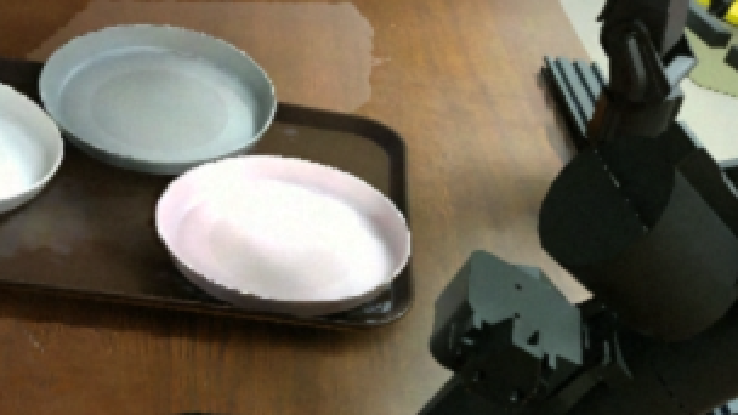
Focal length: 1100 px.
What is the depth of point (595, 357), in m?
0.455
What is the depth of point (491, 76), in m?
1.134
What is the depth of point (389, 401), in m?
0.725
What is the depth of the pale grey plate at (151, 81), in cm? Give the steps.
Actual span ≈ 18.4 cm
Edges: (41, 99), (273, 99)
Span in pixels = 273 − 41 = 232 px
Distance = focal length × actual span ÷ span in pixels = 1100 × 18.4 ÷ 232 = 87.2 cm
